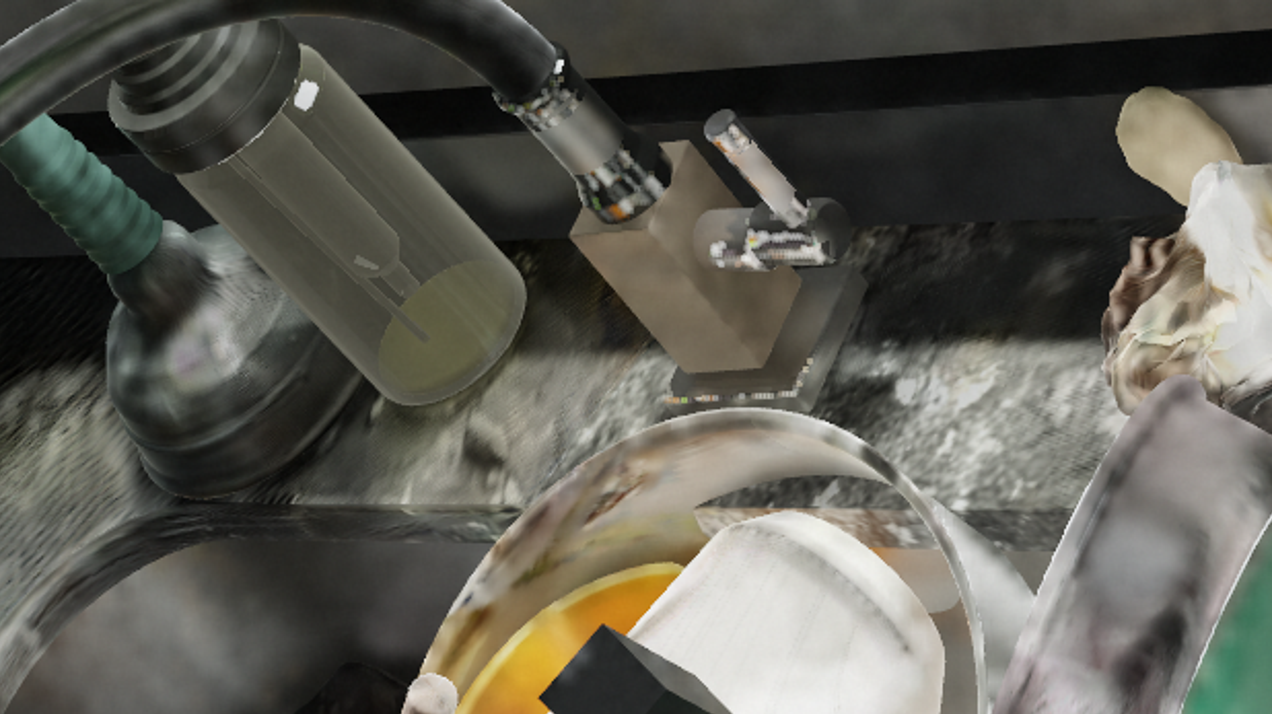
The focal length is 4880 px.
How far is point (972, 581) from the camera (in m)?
1.32
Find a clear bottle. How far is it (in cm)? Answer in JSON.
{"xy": [352, 235], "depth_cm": 147.0}
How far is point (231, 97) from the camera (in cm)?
142.9
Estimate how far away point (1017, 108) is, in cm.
136.7
